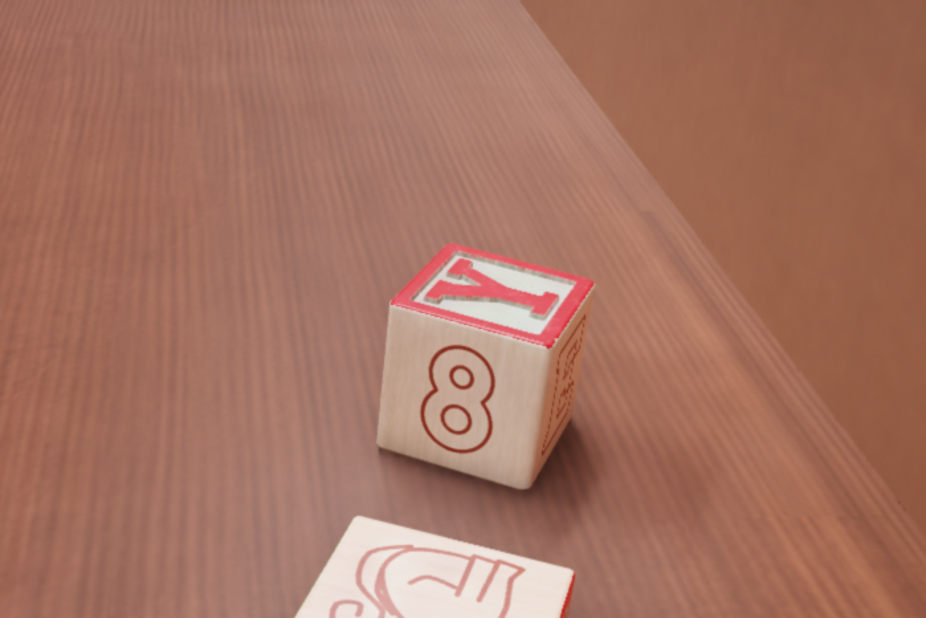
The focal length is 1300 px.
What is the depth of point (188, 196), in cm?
32.1
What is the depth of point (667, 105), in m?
0.364
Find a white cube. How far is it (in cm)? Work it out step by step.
Pixel: (452, 375)
Endpoints: (452, 469), (507, 257)
Apparent span = √((507 - 452)² + (469 - 257)²) = 219 px
Physical span ≈ 4.1 cm
Distance = focal length × physical span / apparent span = 1300 × 4.1 / 219 = 24.3 cm
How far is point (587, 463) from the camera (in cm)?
24.2
